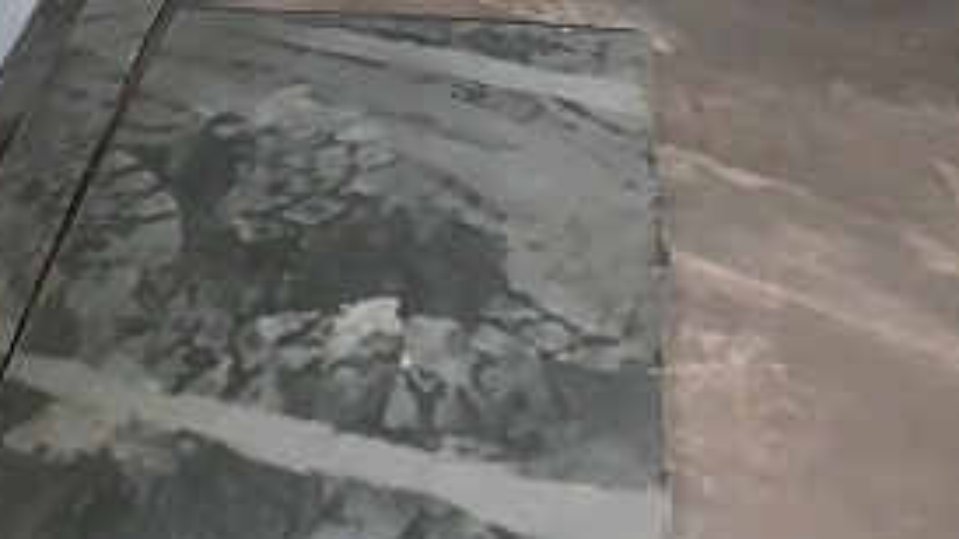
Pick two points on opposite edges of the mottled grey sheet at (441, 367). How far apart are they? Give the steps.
Actual span ~ 28.1 cm
Opposite edges: (112, 347), (664, 381)
Span in pixels = sqrt((664 - 112)**2 + (381 - 347)**2) = 553 px
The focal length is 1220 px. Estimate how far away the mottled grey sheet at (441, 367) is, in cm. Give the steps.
Distance = focal length * actual span / span in pixels = 1220 * 28.1 / 553 = 62.0 cm
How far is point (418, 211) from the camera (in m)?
0.682
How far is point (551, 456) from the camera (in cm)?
57.5
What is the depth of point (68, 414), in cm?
57.1
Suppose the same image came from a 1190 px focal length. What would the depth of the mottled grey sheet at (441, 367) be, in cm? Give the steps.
Distance = focal length * actual span / span in pixels = 1190 * 28.1 / 553 = 60.5 cm
